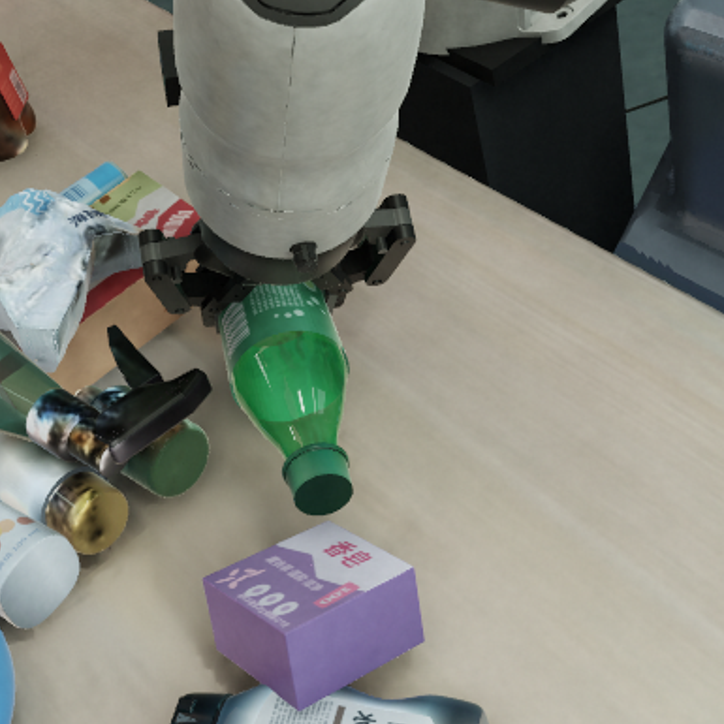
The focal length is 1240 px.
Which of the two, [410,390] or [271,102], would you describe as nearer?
[271,102]

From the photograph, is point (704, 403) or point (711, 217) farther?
point (711, 217)

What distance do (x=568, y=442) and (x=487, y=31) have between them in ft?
1.176

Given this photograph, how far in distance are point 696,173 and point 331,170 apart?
50.4 centimetres

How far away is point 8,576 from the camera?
23.49 inches

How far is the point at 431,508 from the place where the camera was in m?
0.626

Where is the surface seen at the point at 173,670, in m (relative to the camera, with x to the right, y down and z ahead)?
(-0.090, 0.148, 0.594)

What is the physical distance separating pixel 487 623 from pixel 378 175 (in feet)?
0.708

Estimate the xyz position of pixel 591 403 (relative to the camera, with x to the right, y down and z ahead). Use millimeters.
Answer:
(118, 21, 650)

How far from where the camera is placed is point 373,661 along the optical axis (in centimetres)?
53.6

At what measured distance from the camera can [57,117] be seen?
96.3cm

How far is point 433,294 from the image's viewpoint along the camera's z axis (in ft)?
2.398

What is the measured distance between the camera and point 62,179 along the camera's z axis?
0.901 m

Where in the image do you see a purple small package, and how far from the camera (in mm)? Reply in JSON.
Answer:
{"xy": [358, 621], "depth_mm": 527}

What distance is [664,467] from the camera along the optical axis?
613 millimetres

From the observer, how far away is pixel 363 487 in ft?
2.113

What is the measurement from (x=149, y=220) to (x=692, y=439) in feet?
1.156

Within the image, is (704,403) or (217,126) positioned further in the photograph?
(704,403)
